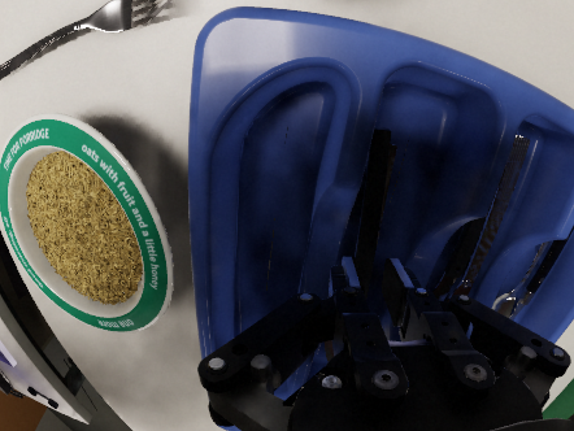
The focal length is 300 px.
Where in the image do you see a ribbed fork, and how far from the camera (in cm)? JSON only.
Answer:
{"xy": [121, 21], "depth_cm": 14.1}

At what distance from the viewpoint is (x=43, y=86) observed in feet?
0.535

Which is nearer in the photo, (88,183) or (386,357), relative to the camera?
(386,357)

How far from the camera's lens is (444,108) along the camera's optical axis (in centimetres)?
14.6

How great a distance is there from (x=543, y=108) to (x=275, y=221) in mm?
164

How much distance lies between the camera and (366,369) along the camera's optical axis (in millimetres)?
66

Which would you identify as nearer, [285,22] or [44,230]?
[285,22]

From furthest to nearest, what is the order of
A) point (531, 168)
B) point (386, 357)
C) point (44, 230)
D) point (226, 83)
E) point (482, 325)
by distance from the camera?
point (44, 230) > point (531, 168) > point (226, 83) > point (482, 325) > point (386, 357)

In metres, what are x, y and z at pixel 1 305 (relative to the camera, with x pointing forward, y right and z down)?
(0.294, -0.433, 0.118)

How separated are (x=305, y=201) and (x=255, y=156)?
0.041 meters

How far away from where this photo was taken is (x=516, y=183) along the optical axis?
0.151 meters

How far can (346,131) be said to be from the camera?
120mm

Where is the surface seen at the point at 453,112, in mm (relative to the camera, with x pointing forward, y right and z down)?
(143, 91, -60)

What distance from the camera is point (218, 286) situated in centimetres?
17.7

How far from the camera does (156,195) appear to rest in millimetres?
194

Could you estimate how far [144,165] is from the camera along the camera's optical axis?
0.185 m

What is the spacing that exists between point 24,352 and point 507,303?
641 mm

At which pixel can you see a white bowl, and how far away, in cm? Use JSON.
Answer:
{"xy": [144, 301], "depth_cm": 17.3}

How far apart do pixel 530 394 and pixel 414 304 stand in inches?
2.34
